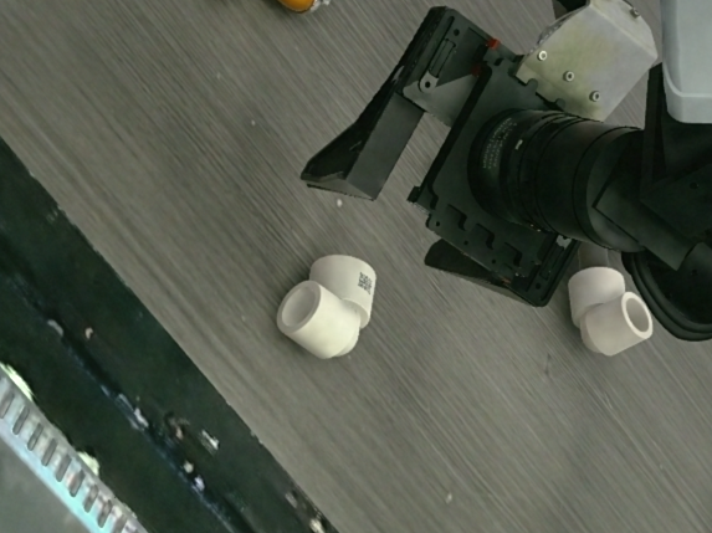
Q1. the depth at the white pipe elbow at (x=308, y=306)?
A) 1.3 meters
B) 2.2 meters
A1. A)

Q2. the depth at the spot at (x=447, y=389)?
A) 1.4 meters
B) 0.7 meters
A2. A)

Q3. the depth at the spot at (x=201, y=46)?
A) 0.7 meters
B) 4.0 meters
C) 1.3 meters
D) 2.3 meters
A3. C)

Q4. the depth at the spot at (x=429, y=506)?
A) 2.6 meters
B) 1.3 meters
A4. B)

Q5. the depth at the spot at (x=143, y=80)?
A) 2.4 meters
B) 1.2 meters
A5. B)

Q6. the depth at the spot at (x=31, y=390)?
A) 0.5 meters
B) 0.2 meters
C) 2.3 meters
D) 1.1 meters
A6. D)

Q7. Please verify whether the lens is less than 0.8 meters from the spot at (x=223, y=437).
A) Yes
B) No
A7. B)

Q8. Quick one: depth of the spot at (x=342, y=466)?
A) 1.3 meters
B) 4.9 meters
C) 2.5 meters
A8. A)

